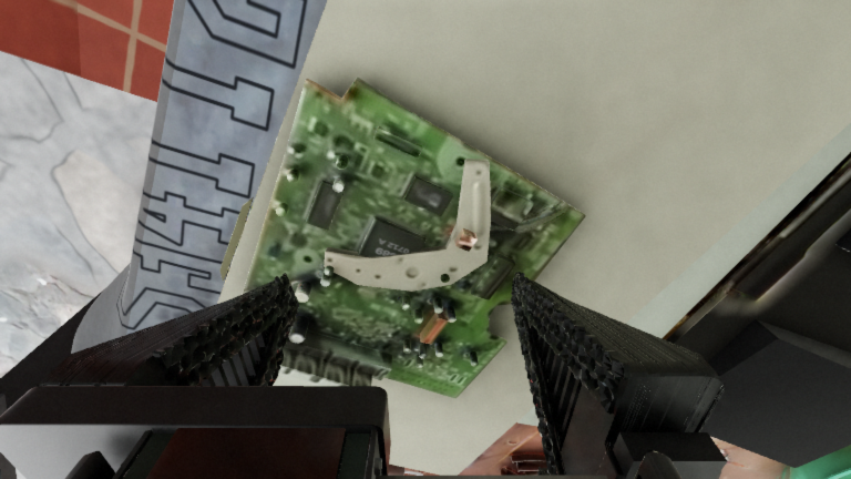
jaw tip to the surface at (452, 464) distance: 22.2 centimeters
sideways move to the surface at (377, 170): 1.1 centimeters left
the surface at (773, 78) fingertip range: 18.0 centimeters
forward distance from the fingertips along the tool axis to the surface at (377, 170): 2.3 centimeters
